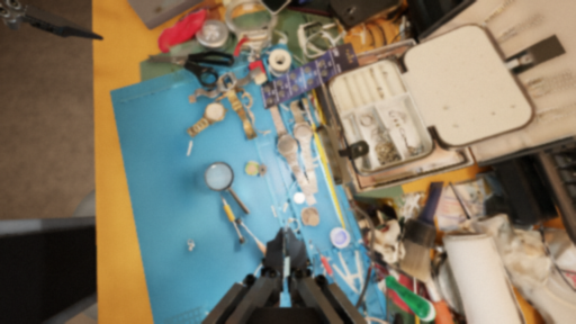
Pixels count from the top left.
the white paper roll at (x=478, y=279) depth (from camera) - 11.1 inches.
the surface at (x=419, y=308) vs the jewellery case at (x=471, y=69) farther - The jewellery case at (x=471, y=69).
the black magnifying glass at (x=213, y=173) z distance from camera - 13.7 inches.
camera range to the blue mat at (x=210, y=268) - 13.0 inches.
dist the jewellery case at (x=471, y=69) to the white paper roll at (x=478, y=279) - 11.3 inches.
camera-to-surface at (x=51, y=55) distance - 47.3 inches.
